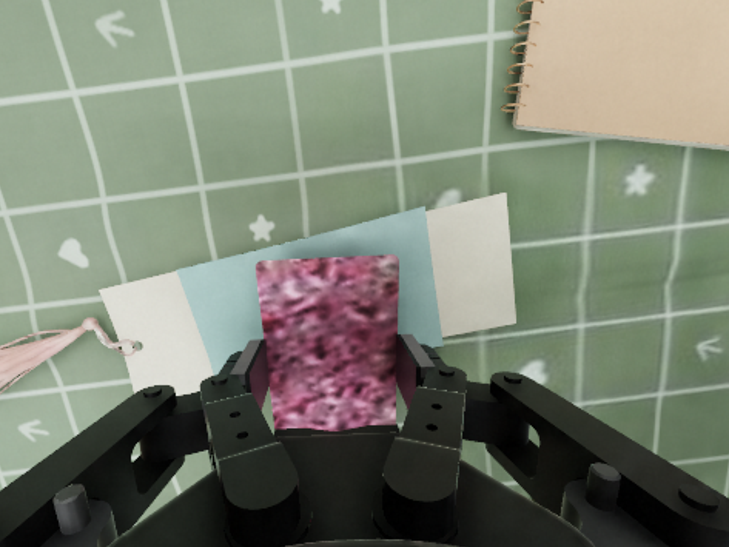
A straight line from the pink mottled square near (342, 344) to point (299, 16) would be 0.145 meters long.
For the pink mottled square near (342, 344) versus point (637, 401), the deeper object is point (637, 401).
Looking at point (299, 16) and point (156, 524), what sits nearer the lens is point (156, 524).
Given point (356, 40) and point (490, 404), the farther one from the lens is point (356, 40).
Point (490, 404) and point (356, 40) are 0.160 meters apart.
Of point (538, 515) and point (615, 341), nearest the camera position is point (538, 515).
